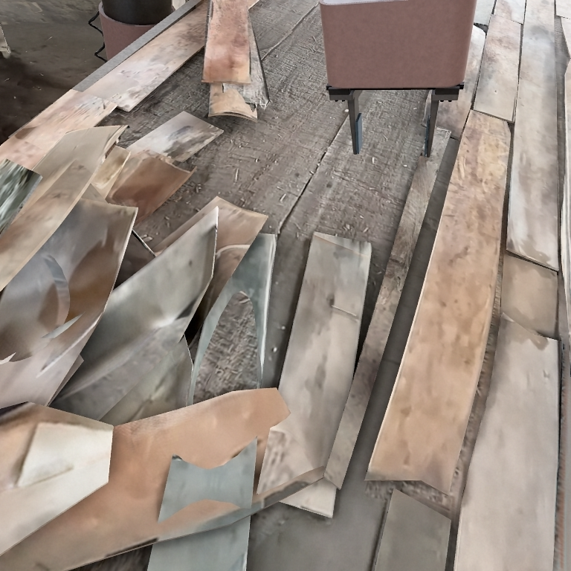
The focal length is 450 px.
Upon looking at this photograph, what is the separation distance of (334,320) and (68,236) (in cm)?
29.2

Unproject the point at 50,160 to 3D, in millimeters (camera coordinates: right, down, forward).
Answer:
(-265, -141, 508)

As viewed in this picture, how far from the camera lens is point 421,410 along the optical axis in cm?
44.1

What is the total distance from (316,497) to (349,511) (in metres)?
0.031

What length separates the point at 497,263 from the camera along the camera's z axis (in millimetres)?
576

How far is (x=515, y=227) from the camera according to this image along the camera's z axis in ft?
2.059

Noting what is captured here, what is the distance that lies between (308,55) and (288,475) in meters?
0.801

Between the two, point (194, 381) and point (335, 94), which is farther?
point (335, 94)

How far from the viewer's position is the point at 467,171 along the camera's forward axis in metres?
0.701

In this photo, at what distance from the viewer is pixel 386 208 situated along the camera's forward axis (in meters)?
0.635

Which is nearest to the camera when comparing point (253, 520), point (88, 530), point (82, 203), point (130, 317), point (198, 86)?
point (88, 530)

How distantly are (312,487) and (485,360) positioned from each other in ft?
0.800

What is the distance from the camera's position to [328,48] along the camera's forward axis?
1.533ft

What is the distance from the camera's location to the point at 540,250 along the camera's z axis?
612 mm

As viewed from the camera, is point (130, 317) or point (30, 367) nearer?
point (30, 367)

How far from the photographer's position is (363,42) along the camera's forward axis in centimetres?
44.9

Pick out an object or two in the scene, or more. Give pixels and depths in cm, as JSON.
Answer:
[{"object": "pale plank", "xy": [498, 514], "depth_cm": 39.6}, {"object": "blue grey plank", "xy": [213, 483], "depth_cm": 38.4}, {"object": "reddish brown plank", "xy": [228, 61], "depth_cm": 75.7}]

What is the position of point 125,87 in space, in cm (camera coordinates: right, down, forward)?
(-25.2, -31.2, 70.9)
